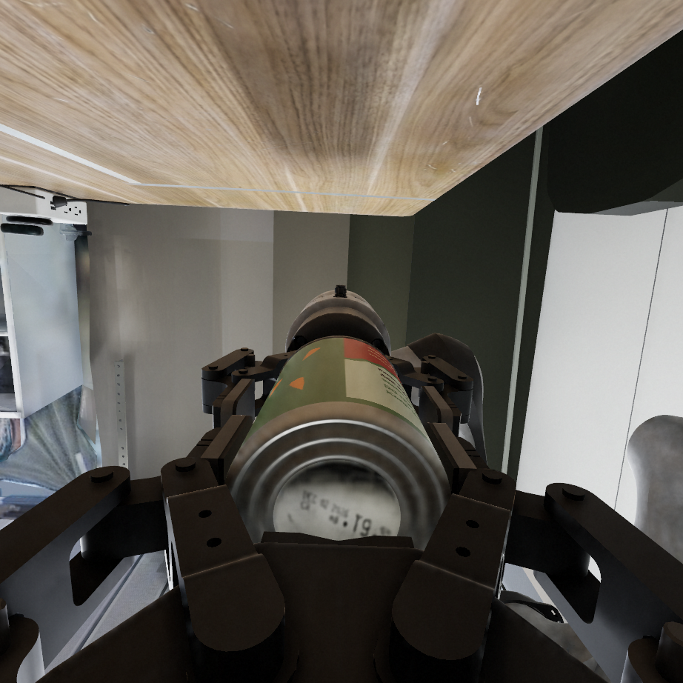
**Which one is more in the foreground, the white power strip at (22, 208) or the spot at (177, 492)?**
the spot at (177, 492)

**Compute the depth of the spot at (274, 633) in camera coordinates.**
around 2.0 inches

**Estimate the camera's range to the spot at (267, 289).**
around 76.8 inches

